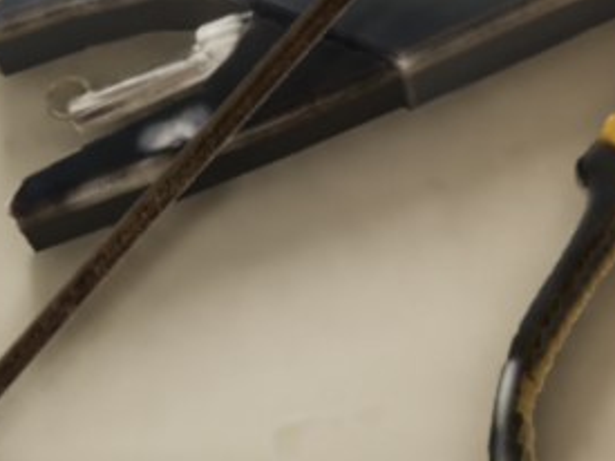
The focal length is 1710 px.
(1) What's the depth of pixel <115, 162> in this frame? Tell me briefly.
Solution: Maybe 407 mm.
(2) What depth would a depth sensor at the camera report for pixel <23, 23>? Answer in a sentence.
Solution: It's 434 mm away.
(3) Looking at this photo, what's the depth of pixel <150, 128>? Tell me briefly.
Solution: 410 mm from the camera.
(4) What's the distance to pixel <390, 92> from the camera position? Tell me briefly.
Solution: Close to 413 mm.
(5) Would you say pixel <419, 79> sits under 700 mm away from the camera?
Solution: Yes
